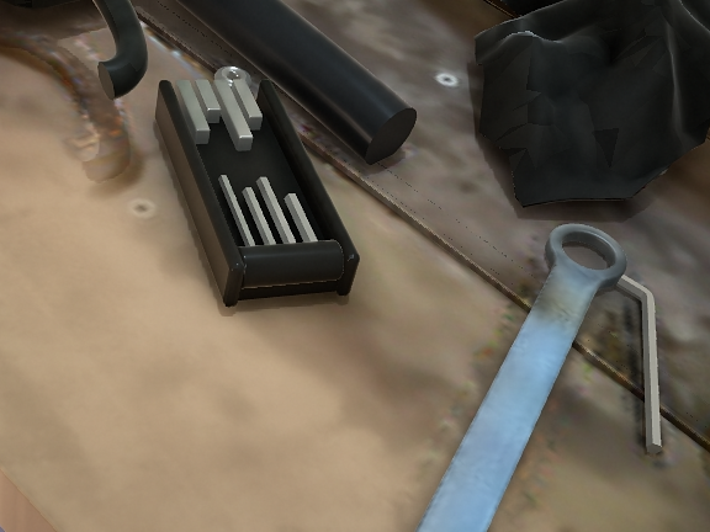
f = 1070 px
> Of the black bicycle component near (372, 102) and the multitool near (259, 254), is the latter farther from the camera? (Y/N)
N.
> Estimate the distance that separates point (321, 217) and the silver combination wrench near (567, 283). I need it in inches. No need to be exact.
3 inches.
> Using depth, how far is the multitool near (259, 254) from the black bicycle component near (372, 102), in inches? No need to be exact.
3 inches.
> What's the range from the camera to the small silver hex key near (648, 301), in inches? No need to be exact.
12 inches.
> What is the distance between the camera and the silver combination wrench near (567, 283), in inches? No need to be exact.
12 inches.
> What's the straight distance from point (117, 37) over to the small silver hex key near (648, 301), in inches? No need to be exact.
7 inches.
